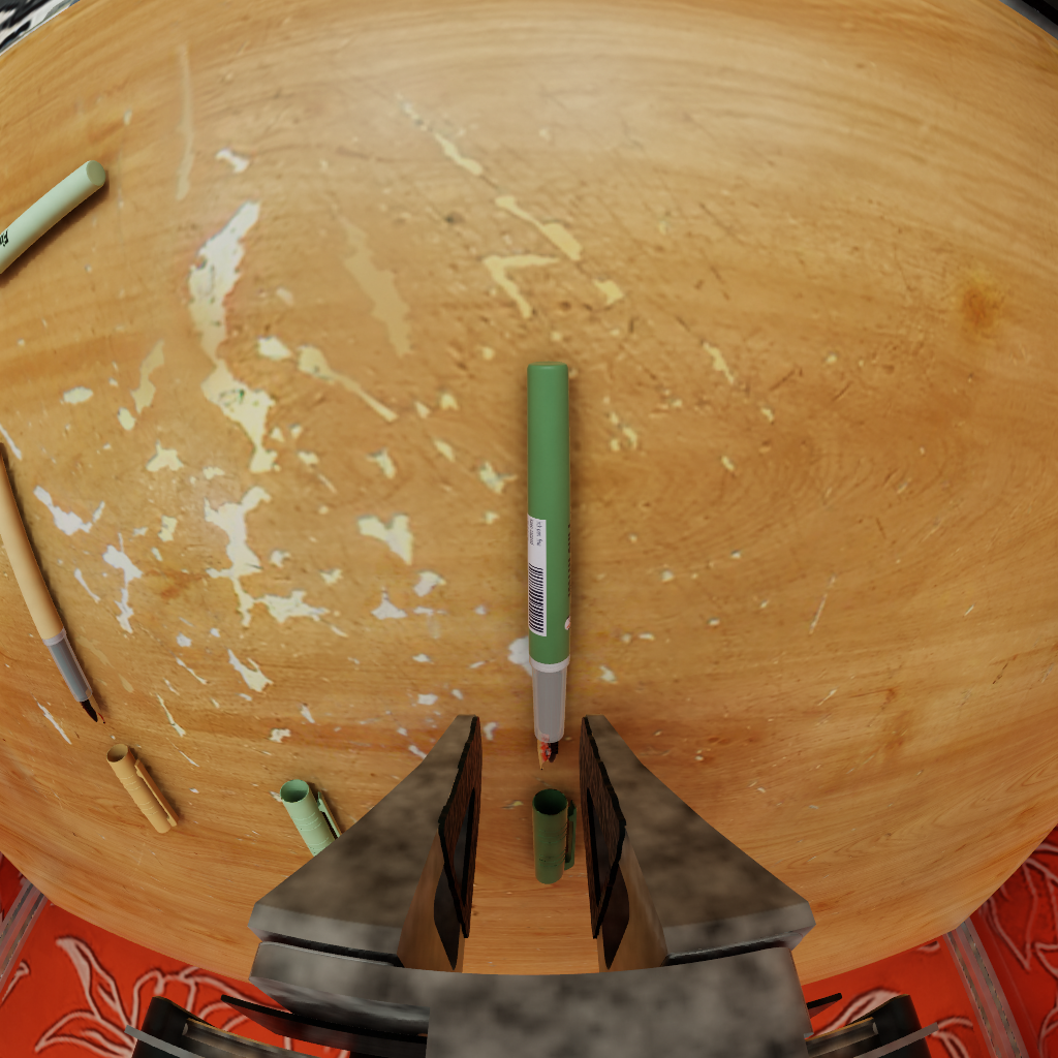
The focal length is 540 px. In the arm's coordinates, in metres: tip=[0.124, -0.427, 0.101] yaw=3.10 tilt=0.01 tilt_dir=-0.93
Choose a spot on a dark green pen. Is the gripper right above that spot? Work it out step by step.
Dark green pen: at (555, 617)
Going straight down, the gripper lands at: (531, 658)
Gap right in the picture ≈ 0.007 m
Gap up in the picture ≈ 0.023 m
Picture right, in the arm's axes = (cos(yaw), sin(yaw)) = (cos(3.10), sin(3.10)) = (-0.999, 0.042)
Picture up, in the arm's axes = (-sin(yaw), cos(yaw)) = (-0.042, -0.999)
Move = gap right × picture right + gap up × picture up = 0.007 × (-0.999, 0.042) + 0.023 × (-0.042, -0.999) = (-0.008, -0.023) m
Target = tip + move = (0.124, -0.427) + (-0.008, -0.023) = (0.116, -0.450) m
Length of the move = √((-0.008)² + (-0.023)²) = 0.024 m
Lined up (within 0.02 m)? 0.024 ≥ 0.02, so no
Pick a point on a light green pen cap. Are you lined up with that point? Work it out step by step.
Light green pen cap: at (311, 815)
Going straight down, the gripper lands at: (531, 658)
Gap right in the picture ≈ -0.087 m
Gap up in the picture ≈ -0.079 m
Picture right, in the arm's axes = (cos(yaw), sin(yaw)) = (cos(3.10), sin(3.10)) = (-0.999, 0.042)
Picture up, in the arm's axes = (-sin(yaw), cos(yaw)) = (-0.042, -0.999)
Move = gap right × picture right + gap up × picture up = -0.087 × (-0.999, 0.042) + (-0.079) × (-0.042, -0.999) = (0.090, 0.075) m
Target = tip + move = (0.124, -0.427) + (0.090, 0.075) = (0.214, -0.352) m
Length of the move = √(0.090² + 0.075²) = 0.117 m
Lined up (within 0.02 m)? 0.117 ≥ 0.02, so no
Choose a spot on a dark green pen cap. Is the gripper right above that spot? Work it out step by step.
Dark green pen cap: at (553, 843)
Going straight down, the gripper lands at: (531, 658)
Gap right in the picture ≈ 0.009 m
Gap up in the picture ≈ -0.082 m
Picture right, in the arm's axes = (cos(yaw), sin(yaw)) = (cos(3.10), sin(3.10)) = (-0.999, 0.042)
Picture up, in the arm's axes = (-sin(yaw), cos(yaw)) = (-0.042, -0.999)
Move = gap right × picture right + gap up × picture up = 0.009 × (-0.999, 0.042) + (-0.082) × (-0.042, -0.999) = (-0.006, 0.082) m
Target = tip + move = (0.124, -0.427) + (-0.006, 0.082) = (0.118, -0.345) m
Length of the move = √((-0.006)² + 0.082²) = 0.082 m
Lined up (within 0.02 m)? 0.082 ≥ 0.02, so no
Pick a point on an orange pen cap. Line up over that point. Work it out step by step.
Orange pen cap: at (139, 786)
Going straight down, the gripper lands at: (531, 658)
Gap right in the picture ≈ -0.184 m
Gap up in the picture ≈ -0.088 m
Picture right, in the arm's axes = (cos(yaw), sin(yaw)) = (cos(3.10), sin(3.10)) = (-0.999, 0.042)
Picture up, in the arm's axes = (-sin(yaw), cos(yaw)) = (-0.042, -0.999)
Move = gap right × picture right + gap up × picture up = -0.184 × (-0.999, 0.042) + (-0.088) × (-0.042, -0.999) = (0.188, 0.080) m
Target = tip + move = (0.124, -0.427) + (0.188, 0.080) = (0.312, -0.347) m
Length of the move = √(0.188² + 0.080²) = 0.204 m
Lined up already (within 0.02 m)? 0.204 ≥ 0.02, so no
